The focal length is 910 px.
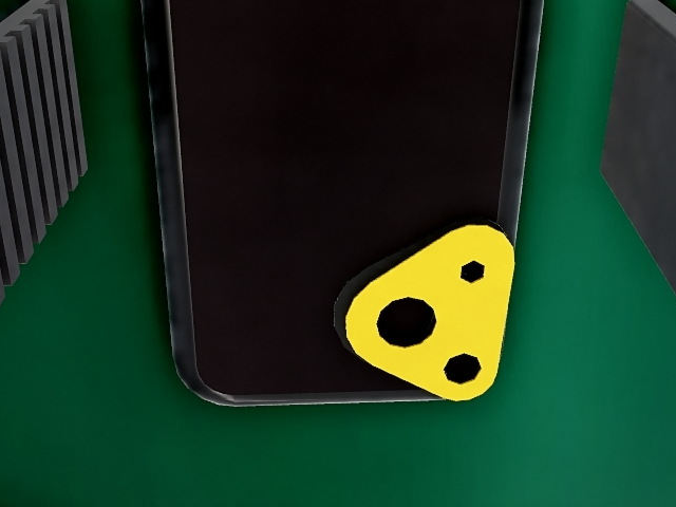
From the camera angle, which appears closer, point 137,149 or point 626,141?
point 626,141

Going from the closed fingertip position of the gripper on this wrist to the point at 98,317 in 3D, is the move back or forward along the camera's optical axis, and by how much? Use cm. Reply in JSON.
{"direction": "forward", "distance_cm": 2.4}

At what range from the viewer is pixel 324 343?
126mm

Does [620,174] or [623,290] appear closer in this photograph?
[620,174]

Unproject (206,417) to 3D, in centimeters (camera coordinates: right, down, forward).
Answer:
(-2.1, 2.6, 14.2)

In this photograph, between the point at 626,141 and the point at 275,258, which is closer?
the point at 626,141

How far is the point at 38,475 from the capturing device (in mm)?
146

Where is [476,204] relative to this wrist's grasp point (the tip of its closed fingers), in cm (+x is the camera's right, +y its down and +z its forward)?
(1.7, 1.5, 0.9)

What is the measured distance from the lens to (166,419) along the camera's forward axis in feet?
0.466

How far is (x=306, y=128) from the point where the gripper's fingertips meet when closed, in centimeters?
0.8

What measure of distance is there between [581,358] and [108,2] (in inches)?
3.41

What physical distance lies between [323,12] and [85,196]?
0.043m

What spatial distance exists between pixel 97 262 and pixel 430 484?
66mm

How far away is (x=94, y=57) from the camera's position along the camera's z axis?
114mm

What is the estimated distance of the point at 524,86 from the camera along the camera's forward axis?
111mm

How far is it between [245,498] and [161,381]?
2.7cm

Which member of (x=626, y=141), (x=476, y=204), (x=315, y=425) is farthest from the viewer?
(x=315, y=425)

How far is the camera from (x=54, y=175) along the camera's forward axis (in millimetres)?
96

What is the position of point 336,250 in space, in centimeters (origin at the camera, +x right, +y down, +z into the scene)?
(0.0, 0.0, 12.0)

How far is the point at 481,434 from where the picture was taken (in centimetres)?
14.8

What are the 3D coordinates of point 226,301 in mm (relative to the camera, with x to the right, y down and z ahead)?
(-15, 6, 122)

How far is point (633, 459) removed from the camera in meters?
0.153

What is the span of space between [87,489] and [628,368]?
3.50 inches

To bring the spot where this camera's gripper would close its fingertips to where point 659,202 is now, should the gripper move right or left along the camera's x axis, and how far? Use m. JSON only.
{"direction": "right", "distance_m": 0.030}

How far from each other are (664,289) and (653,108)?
55 mm

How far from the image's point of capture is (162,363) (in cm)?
13.7

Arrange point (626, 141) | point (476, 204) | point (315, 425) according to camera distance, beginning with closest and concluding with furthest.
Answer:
point (626, 141) → point (476, 204) → point (315, 425)
